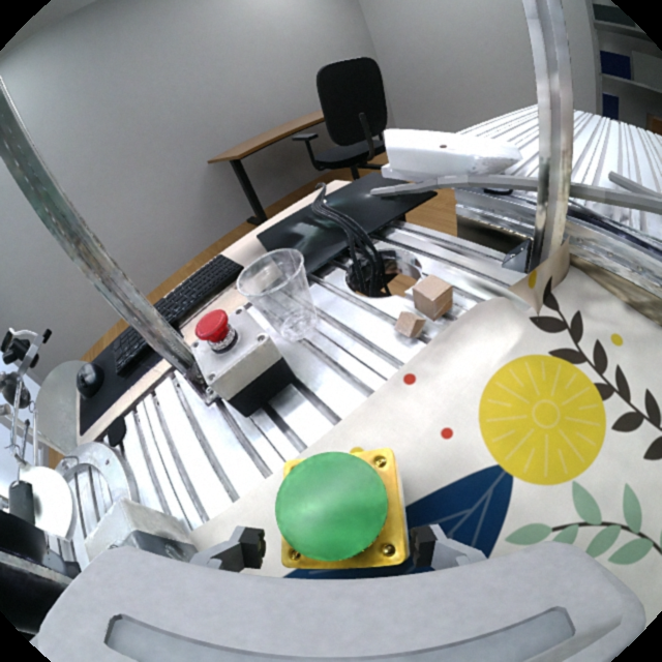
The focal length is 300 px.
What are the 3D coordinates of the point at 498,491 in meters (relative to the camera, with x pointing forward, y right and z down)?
(0.176, 0.125, 0.120)

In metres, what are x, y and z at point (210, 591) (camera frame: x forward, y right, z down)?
(0.070, -0.042, 0.090)

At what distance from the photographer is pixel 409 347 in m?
0.292

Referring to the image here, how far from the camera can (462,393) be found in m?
0.239

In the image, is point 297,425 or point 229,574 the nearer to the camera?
point 229,574

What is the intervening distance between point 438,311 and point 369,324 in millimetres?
76

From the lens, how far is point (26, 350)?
331 millimetres

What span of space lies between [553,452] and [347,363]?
213 mm

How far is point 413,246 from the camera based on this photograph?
401mm

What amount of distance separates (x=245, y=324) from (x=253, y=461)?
0.443 feet

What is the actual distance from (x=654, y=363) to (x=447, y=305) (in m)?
0.248

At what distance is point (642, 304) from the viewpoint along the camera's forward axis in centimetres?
20.2

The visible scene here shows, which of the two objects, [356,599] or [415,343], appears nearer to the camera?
[356,599]

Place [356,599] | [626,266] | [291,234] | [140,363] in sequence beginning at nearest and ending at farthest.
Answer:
[356,599], [626,266], [140,363], [291,234]

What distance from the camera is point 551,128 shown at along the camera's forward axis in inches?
6.56

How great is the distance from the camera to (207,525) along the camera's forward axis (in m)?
0.217

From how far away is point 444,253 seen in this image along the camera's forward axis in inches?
14.62

